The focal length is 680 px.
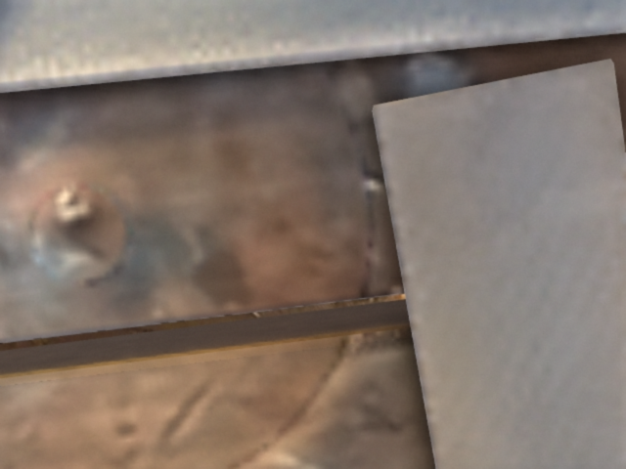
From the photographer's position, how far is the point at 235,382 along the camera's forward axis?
11.6cm

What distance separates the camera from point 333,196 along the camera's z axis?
11.0cm

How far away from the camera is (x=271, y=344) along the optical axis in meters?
0.115

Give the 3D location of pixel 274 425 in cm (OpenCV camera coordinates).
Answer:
(-0.7, 3.3, 11.6)

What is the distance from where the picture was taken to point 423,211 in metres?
0.106

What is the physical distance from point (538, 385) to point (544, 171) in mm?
34

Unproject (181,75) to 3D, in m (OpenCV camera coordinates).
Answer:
(-0.021, -0.025, 0.108)

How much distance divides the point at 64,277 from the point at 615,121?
0.091 meters

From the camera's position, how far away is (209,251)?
112 millimetres

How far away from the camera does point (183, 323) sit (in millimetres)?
842

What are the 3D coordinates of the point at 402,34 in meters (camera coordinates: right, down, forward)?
(0.013, -0.030, 0.101)

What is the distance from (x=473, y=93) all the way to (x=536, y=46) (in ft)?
0.042

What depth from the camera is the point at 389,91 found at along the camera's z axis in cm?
10.7

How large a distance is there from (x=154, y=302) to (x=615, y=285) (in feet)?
0.243

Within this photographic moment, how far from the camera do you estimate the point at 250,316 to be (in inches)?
32.98

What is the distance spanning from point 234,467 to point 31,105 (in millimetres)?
69

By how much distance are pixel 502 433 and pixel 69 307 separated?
74 mm

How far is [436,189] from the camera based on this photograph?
0.105 m
